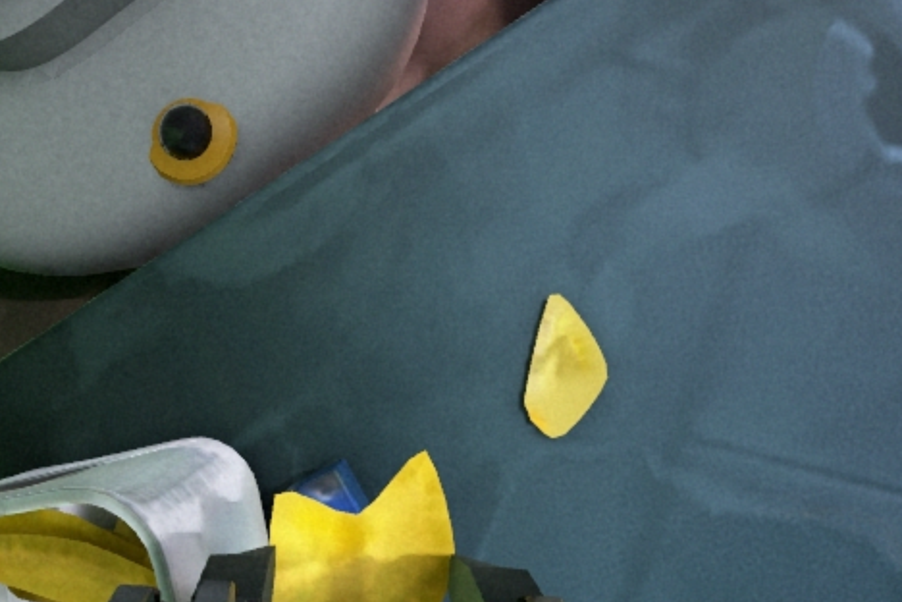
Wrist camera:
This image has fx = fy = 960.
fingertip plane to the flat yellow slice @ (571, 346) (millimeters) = 134
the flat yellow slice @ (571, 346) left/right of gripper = right
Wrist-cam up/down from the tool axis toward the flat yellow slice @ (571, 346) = up
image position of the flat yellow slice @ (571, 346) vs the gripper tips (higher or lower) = higher
